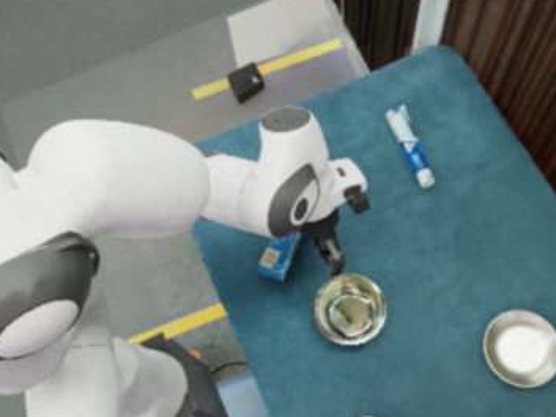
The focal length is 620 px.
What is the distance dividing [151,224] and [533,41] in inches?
34.15

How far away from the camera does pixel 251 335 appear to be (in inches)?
45.09

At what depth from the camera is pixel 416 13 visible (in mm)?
1331

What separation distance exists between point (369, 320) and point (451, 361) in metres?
0.162

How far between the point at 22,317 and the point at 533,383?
878mm

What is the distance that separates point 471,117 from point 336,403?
0.644 m

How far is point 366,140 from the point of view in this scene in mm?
1280

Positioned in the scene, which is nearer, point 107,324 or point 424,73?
point 107,324

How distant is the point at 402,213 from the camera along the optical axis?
47.59 inches

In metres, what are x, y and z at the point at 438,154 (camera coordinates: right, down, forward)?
(0.329, -0.110, 1.250)

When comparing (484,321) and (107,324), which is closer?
(107,324)

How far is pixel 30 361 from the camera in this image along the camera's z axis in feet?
2.110

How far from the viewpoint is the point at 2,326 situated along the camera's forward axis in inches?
18.52

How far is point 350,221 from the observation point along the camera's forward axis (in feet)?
3.982

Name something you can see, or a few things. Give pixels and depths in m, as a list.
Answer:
- silver metal bowl (344, 321): 1.135 m
- black block (249, 76): 2.184 m
- round metal dish (528, 351): 1.078 m

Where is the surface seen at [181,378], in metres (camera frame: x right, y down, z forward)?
(-0.169, 0.301, 1.112)

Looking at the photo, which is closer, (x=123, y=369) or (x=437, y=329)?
(x=123, y=369)

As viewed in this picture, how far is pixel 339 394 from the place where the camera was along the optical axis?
3.568 feet
